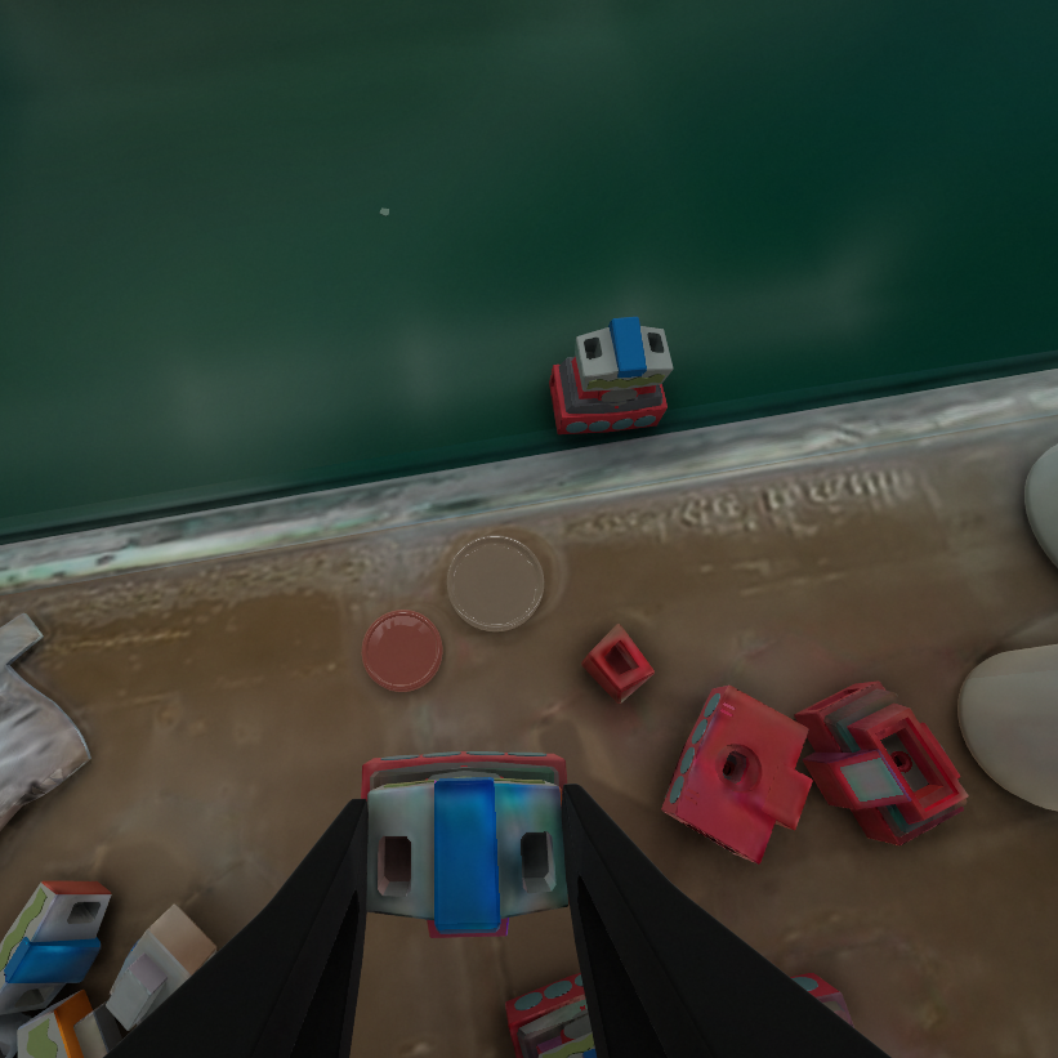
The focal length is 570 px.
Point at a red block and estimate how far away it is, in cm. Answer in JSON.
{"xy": [741, 745], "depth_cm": 19.4}
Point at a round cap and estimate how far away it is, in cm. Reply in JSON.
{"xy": [507, 570], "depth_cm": 24.2}
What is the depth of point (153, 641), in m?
0.236
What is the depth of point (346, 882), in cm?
8.8
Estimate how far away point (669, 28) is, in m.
0.363
